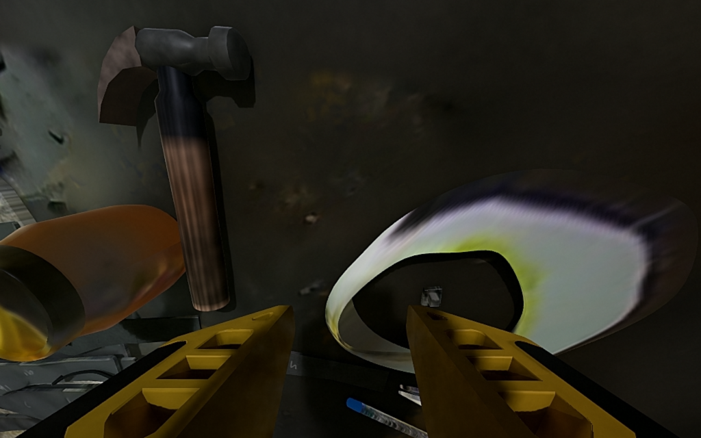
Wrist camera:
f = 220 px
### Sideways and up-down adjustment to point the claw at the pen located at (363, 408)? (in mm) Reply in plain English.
13 mm to the right and 194 mm down in the gripper's frame.

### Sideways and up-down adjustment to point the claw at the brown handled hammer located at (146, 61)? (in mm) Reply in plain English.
123 mm to the left and 108 mm up in the gripper's frame.

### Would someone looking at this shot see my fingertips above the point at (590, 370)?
Yes.

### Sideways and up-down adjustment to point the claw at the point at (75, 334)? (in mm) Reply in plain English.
149 mm to the left and 33 mm down in the gripper's frame.

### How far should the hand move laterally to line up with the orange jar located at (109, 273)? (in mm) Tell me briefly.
139 mm to the left, approximately.

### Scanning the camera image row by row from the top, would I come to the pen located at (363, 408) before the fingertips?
No.

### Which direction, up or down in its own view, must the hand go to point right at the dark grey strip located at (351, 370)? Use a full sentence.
Go down to aim at the dark grey strip located at (351, 370).

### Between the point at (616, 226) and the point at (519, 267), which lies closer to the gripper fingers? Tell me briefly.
That would be the point at (519, 267).

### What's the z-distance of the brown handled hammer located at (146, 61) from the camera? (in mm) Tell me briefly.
It's 134 mm away.

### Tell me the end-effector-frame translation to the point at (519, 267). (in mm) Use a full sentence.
Move 123 mm to the right, 23 mm down and 72 mm forward.

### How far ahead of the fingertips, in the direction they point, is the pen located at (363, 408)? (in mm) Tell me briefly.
About 73 mm along the axis.

